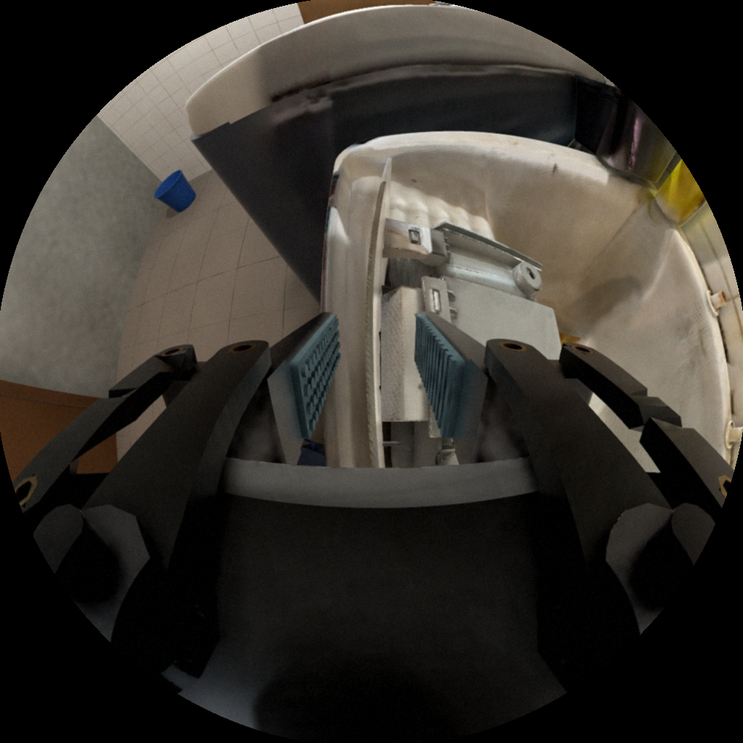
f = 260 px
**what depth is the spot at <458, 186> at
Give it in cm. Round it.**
Its depth is about 23 cm.

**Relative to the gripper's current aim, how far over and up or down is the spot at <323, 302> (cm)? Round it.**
Adjust 4 cm left and 1 cm up.

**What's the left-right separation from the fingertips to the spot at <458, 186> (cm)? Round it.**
Looks like 9 cm right.

